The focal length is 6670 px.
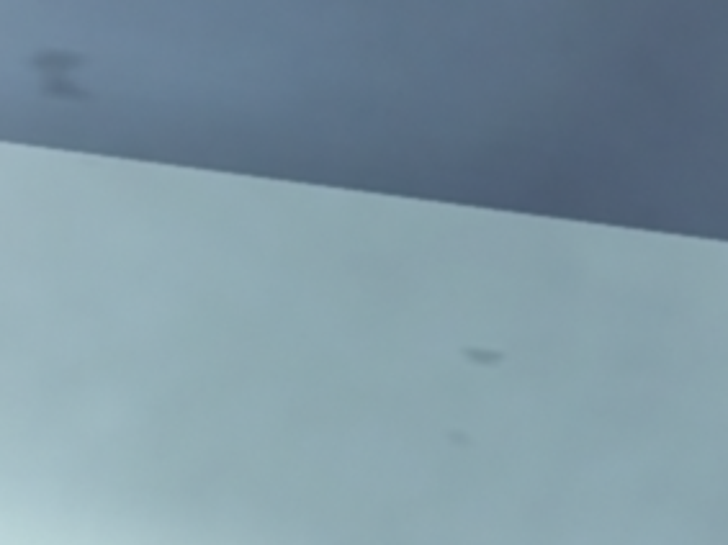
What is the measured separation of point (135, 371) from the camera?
4.700m

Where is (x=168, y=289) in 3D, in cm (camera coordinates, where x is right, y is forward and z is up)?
(-13.9, 474.3, -1.2)

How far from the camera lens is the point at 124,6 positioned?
4.896 m

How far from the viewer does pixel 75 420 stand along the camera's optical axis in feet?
15.338

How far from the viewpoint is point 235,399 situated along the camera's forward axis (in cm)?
468.6

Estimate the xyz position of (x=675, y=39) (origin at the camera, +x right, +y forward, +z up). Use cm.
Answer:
(22.7, 487.8, 17.0)

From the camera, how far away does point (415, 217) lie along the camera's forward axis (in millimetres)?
4781

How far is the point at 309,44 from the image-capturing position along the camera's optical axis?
4875mm

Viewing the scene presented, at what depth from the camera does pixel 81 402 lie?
468.4cm

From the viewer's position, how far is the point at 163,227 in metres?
4.776

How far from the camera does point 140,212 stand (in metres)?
4.784

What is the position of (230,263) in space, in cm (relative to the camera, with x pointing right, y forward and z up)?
(-9.5, 475.7, 0.6)

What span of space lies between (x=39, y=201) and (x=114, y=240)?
64mm

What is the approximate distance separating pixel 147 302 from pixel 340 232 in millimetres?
150
